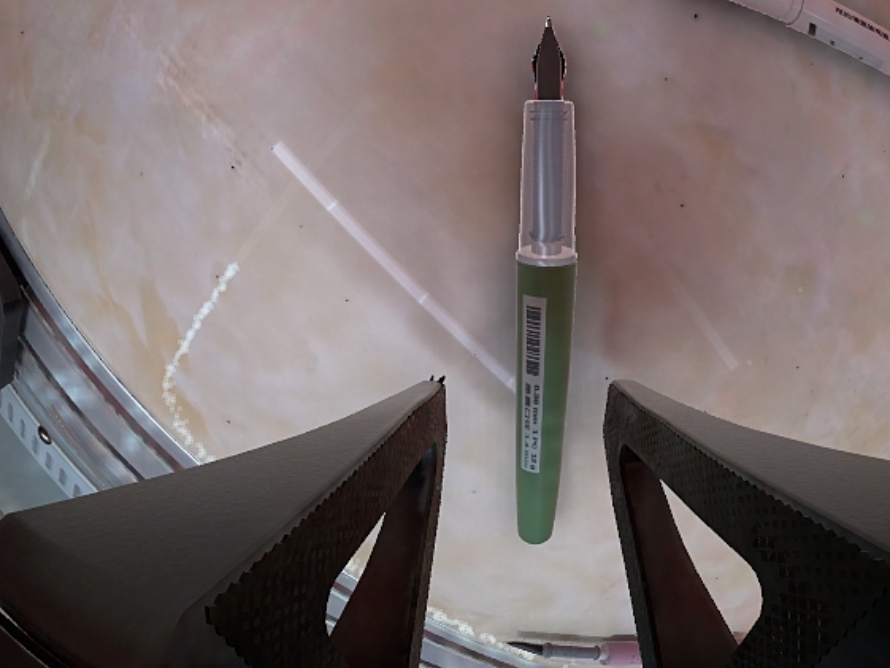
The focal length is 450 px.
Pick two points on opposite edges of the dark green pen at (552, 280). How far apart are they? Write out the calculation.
True span ≈ 1.1 cm
Edge pixels: (515, 280), (575, 280)
Span in the image = 575 − 515 = 60 px
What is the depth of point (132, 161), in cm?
8.4
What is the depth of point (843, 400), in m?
0.11
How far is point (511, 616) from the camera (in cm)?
13.9
